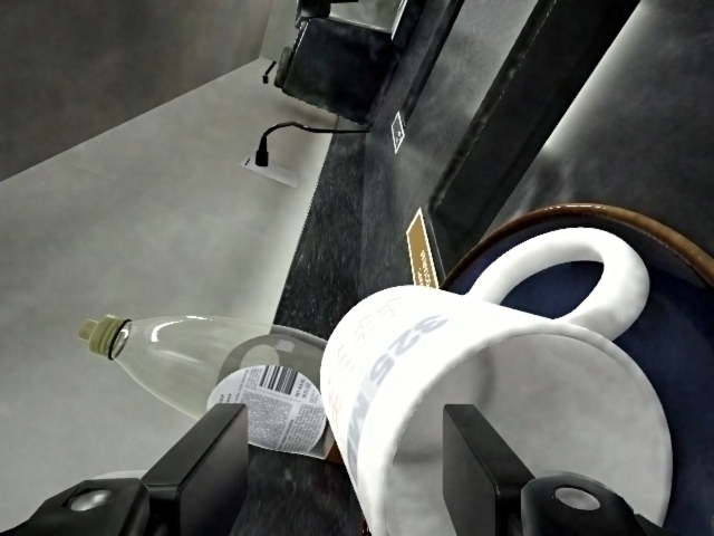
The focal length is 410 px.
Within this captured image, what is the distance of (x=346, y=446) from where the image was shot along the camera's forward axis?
119mm

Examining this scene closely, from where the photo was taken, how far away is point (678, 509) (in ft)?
0.34

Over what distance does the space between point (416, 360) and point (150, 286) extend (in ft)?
1.39

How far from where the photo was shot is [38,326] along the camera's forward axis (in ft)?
1.18

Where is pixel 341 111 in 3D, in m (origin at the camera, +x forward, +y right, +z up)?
(1.137, -0.042, 0.435)

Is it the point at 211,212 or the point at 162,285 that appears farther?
the point at 211,212

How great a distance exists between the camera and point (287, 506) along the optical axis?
1.025 feet

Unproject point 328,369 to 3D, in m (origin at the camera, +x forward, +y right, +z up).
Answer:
(0.161, -0.011, -0.040)

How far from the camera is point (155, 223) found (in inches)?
21.21

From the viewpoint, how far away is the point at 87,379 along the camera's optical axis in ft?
1.12

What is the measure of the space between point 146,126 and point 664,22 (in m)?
0.79

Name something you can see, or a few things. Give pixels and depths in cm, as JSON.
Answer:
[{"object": "black countertop appliance", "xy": [326, 48], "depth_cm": 105.5}]

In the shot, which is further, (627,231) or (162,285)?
(162,285)

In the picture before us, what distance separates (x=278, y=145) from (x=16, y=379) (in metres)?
0.72

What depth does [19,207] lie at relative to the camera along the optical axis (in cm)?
46.6

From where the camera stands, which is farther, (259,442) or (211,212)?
(211,212)

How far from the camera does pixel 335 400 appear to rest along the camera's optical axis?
0.460 feet

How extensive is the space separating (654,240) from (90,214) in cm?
56.7
